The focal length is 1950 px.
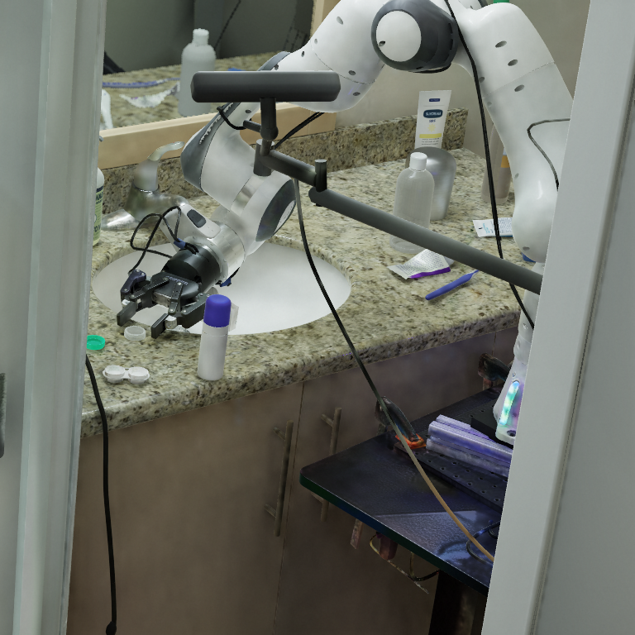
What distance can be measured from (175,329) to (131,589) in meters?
0.499

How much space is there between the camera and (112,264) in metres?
3.108

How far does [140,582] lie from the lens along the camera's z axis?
2.829 m

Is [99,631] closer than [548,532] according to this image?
No

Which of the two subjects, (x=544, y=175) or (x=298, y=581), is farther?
(x=298, y=581)

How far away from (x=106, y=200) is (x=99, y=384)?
0.577m

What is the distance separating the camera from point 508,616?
5.452 ft

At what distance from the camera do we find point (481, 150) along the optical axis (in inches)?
144.46

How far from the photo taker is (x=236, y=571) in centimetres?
294.7

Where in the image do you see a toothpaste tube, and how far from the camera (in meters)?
(427, 264), 3.108 meters

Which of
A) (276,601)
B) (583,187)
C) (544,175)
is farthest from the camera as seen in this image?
(276,601)

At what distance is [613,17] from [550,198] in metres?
1.133

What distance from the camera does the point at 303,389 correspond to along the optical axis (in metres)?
2.867

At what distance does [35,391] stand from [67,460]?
141mm

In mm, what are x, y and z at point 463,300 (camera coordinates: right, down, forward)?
(227, -26, 3028)

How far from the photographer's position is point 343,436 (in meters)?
2.964

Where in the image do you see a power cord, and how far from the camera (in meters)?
(105, 445), 2.593 meters

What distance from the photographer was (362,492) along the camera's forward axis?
8.887 ft

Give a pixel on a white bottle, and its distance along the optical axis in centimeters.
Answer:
(207, 365), 269.4 centimeters

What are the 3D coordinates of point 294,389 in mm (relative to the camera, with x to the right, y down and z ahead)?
(-33, 106, 2855)
